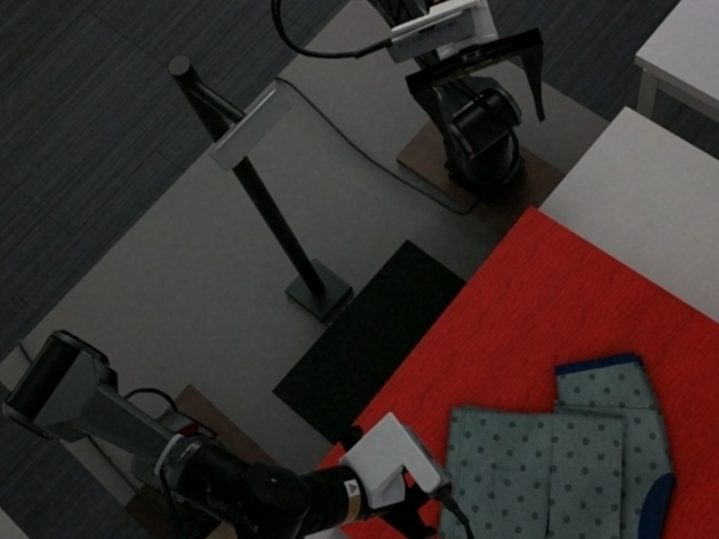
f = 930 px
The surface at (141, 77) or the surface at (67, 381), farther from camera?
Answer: the surface at (141, 77)
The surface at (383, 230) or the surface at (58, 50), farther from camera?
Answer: the surface at (58, 50)
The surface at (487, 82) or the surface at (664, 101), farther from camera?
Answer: the surface at (664, 101)
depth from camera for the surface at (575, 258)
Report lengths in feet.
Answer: 4.0 feet
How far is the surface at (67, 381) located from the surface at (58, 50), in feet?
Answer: 6.4 feet
